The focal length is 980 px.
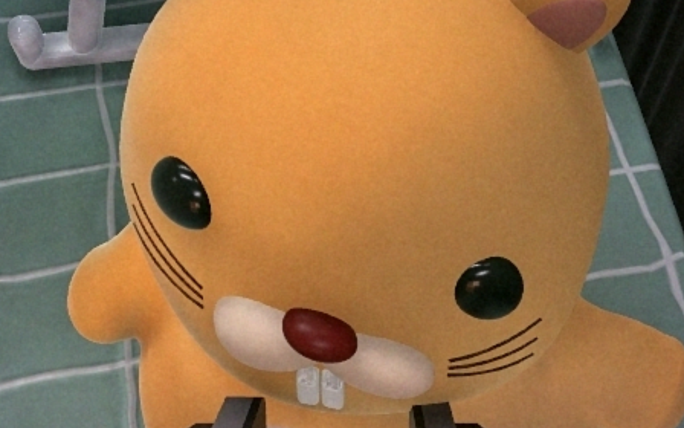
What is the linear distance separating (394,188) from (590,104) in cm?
4.4

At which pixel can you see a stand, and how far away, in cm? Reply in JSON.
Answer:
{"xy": [29, 52], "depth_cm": 36.6}

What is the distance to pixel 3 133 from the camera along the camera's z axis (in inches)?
14.32

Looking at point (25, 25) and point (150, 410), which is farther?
point (25, 25)

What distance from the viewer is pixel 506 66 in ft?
0.449

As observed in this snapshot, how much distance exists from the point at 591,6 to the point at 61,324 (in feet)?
0.777

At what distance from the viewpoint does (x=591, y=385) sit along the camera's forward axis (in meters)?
0.216

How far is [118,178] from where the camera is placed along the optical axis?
35.4 centimetres

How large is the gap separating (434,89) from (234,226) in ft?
0.115

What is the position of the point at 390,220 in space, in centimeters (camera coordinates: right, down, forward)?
(0.7, 0.1, 13.5)

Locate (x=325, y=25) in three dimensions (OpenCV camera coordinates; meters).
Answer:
(-0.002, -0.026, 0.135)

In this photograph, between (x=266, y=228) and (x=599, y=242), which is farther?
(x=599, y=242)

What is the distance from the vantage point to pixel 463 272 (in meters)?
0.143

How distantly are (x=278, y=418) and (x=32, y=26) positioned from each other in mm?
217

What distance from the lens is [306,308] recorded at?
0.486 ft

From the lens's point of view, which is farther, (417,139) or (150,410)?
(150,410)

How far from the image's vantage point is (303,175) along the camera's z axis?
13.3 centimetres

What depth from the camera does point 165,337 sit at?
231 millimetres
